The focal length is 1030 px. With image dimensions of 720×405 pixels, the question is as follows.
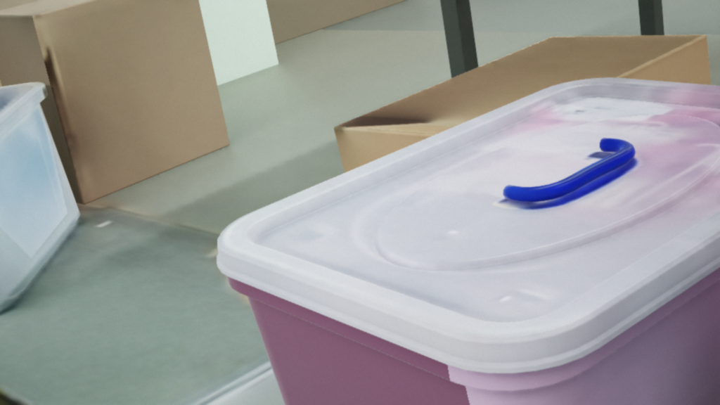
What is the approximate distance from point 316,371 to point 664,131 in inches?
16.35

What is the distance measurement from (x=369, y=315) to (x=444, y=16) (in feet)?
4.237

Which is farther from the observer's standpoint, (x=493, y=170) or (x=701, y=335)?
(x=493, y=170)

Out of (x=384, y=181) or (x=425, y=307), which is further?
(x=384, y=181)

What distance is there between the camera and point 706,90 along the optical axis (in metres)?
1.080

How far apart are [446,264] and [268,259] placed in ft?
0.492

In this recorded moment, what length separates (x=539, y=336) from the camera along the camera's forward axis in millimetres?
648

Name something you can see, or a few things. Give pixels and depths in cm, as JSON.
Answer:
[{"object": "storage box lid", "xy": [522, 214], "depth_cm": 86.2}]

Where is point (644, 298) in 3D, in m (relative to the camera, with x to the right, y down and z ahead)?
(0.192, 0.065, 0.692)

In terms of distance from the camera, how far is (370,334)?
0.752 m

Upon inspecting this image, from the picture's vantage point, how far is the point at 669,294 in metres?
0.706

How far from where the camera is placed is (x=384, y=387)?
79.5 centimetres

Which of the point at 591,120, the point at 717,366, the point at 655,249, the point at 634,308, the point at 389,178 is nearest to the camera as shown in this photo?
the point at 634,308

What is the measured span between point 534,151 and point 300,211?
240 millimetres

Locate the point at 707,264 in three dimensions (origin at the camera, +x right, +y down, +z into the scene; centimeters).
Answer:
(24.9, 4.4, 73.6)

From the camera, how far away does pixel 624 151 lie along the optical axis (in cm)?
91.7

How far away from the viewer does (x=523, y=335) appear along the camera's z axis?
2.131 feet

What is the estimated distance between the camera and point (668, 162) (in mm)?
919
